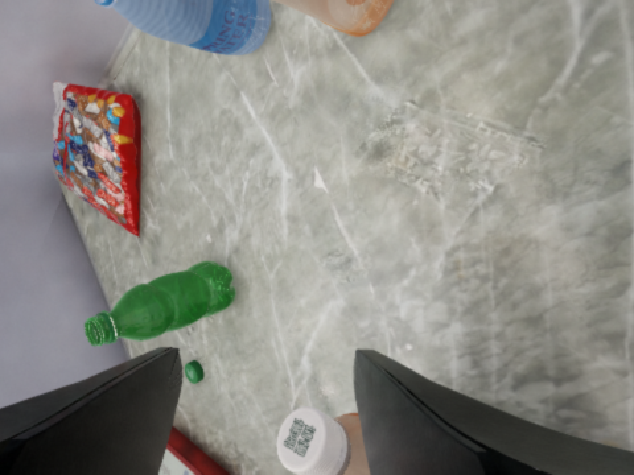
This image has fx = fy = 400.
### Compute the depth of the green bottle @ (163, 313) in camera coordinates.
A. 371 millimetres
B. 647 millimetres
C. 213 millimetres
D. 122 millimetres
A

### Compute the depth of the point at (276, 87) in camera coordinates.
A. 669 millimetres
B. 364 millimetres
B

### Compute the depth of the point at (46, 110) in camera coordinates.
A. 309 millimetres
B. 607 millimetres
B

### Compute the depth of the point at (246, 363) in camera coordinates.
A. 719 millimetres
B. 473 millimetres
B

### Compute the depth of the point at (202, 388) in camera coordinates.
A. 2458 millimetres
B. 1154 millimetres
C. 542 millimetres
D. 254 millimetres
C

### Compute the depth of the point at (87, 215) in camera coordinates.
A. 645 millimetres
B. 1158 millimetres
A

